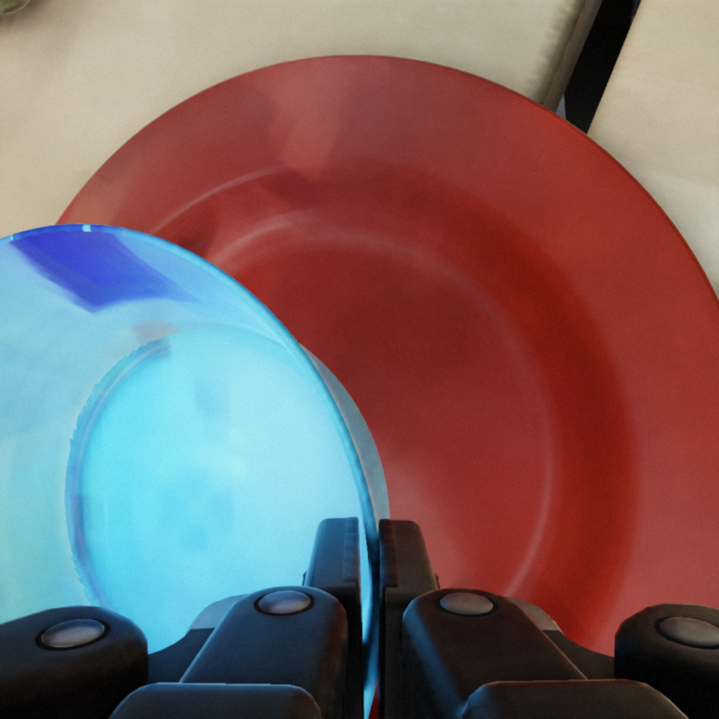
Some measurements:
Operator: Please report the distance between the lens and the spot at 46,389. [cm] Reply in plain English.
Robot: The camera sees the spot at 46,389 at a depth of 15.4 cm.
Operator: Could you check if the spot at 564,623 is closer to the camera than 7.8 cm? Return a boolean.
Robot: false
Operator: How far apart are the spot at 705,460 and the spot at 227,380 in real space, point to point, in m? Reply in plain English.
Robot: The segment joining the spot at 705,460 and the spot at 227,380 has a length of 0.126 m.
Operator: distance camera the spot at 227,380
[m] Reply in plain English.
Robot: The spot at 227,380 appears at a camera distance of 0.152 m.
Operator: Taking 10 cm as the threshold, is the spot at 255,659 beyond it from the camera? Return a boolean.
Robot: false
